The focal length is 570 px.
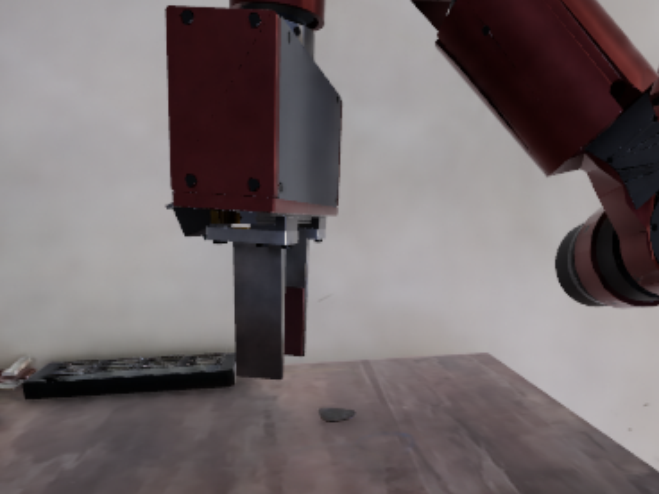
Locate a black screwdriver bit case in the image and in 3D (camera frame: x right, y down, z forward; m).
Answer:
(47, 391), at (-0.215, 0.121, 0.461)

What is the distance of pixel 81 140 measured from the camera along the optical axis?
51.6cm

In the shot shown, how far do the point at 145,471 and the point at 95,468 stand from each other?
0.104ft

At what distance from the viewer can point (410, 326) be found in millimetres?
541

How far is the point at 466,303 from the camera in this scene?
0.54 meters

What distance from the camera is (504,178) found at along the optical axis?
1.772 feet

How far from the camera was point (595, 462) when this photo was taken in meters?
0.29

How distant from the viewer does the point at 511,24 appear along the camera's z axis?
288 mm

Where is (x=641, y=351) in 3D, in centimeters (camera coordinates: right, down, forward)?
(33.9, 11.6, 55.8)

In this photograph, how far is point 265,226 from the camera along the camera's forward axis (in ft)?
0.89

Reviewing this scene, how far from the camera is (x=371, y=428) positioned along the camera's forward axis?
14.13 inches

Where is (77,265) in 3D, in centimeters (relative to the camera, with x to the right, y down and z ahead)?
(-20.6, 2.7, 52.0)

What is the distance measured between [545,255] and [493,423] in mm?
242
